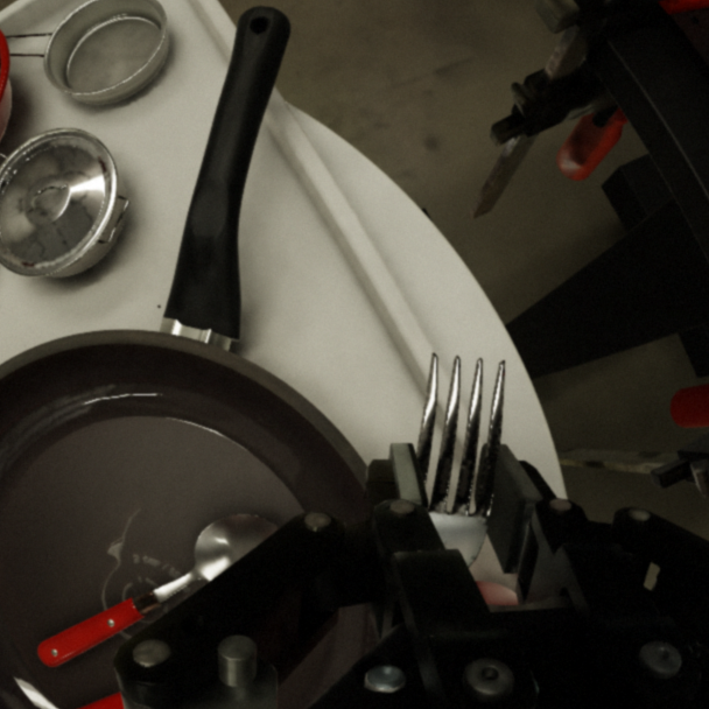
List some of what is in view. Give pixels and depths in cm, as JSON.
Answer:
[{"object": "fork", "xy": [469, 540], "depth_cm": 15.6}, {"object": "round silver cookware", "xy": [29, 198], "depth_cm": 31.1}]

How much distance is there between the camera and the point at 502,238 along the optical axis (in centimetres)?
111.0

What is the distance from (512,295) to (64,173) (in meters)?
0.921

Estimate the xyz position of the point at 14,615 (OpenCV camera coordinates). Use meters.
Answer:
(-0.222, 0.178, 0.310)

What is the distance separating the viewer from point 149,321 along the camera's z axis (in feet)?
1.116

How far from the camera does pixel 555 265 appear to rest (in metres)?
1.103

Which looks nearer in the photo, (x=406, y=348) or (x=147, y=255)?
(x=406, y=348)

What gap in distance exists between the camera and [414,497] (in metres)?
0.131

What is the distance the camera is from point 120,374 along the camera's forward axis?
0.316m

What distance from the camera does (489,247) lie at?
1.107 meters

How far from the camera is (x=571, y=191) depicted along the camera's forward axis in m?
1.124

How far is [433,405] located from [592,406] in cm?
102.1

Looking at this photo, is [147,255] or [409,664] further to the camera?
[147,255]

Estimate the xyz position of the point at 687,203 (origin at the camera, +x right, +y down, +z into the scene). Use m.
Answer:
(0.143, -0.062, 0.212)

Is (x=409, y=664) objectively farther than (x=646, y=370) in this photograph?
No

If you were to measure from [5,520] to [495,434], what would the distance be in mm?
326

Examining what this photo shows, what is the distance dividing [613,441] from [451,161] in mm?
650

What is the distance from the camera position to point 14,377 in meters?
0.285
